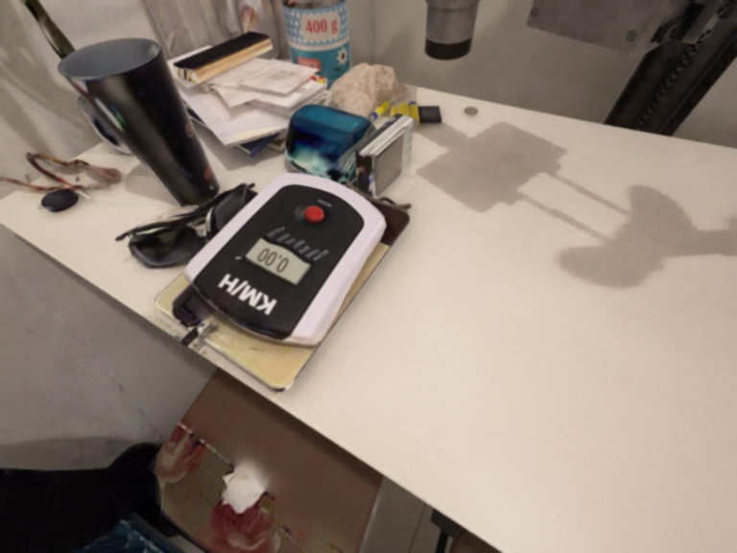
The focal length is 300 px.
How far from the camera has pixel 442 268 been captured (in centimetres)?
28.6

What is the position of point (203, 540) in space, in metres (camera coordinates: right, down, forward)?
(-0.236, 0.377, 0.426)

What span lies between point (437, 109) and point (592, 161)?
218mm

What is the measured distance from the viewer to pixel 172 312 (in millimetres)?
247

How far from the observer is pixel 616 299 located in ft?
0.85

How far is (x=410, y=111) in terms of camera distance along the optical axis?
430 millimetres

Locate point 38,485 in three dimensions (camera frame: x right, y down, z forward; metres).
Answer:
(-0.322, 0.204, 0.291)

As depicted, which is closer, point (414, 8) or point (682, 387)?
point (682, 387)

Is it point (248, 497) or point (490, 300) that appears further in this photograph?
point (248, 497)

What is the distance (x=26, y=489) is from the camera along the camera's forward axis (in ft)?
0.89

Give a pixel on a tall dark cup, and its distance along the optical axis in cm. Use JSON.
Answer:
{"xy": [128, 102], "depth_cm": 24.1}

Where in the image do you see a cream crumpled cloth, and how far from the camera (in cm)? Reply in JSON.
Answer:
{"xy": [360, 82], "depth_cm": 44.1}

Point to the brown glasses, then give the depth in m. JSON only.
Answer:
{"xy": [107, 172], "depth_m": 0.370}

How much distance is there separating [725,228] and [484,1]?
862 millimetres

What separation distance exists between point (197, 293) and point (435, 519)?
80.5 cm

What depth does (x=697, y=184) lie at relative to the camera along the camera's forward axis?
0.33 meters

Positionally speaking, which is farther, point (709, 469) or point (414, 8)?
point (414, 8)

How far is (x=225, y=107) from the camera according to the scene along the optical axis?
0.39m

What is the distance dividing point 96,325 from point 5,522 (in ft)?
1.23

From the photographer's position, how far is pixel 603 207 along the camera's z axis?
32.2 cm
